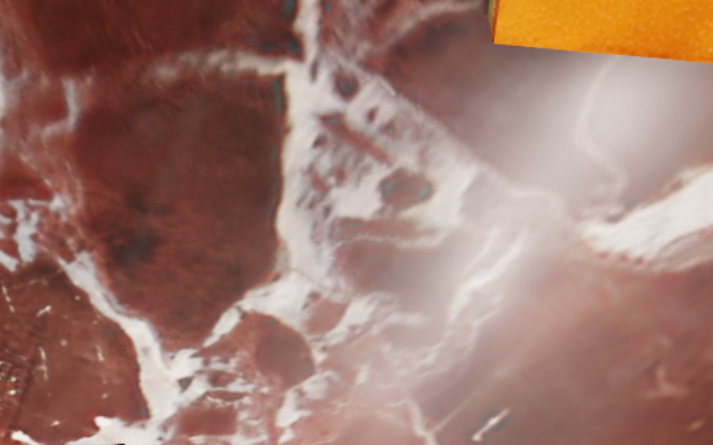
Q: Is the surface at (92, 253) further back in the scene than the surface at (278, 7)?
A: yes
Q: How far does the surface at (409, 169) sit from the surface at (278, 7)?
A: I get 4.9 cm.
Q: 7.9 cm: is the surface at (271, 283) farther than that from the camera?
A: yes
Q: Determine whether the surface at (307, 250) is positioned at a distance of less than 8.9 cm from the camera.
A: no
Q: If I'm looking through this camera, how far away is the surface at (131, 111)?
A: Roughly 16.7 cm from the viewpoint.
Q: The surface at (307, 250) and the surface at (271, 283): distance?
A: About 1.5 cm.
